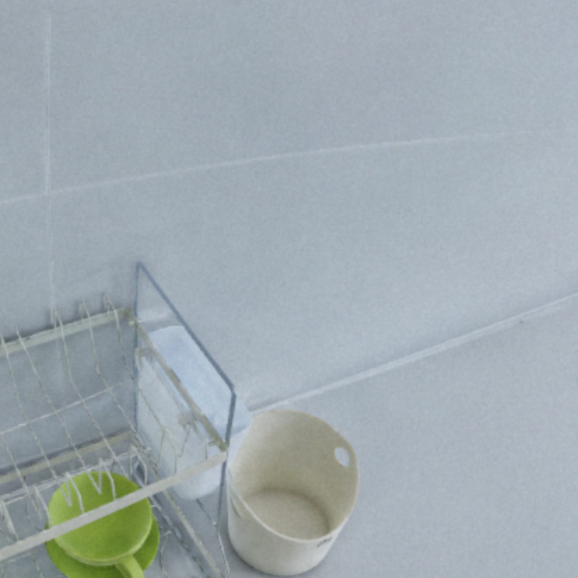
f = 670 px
Query: Let me know the depth of the cream bucket near <308, 490>. I need it in inches. Return JSON.
Result: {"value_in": 32.2}
Query: I'd like the distance from the camera to the spot at <340, 472>. I need it in inches. Return JSON.
Result: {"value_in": 30.1}
Query: So how far away from us is the spot at <254, 550> in this picture, in inches? Return JSON.
Result: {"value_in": 27.8}
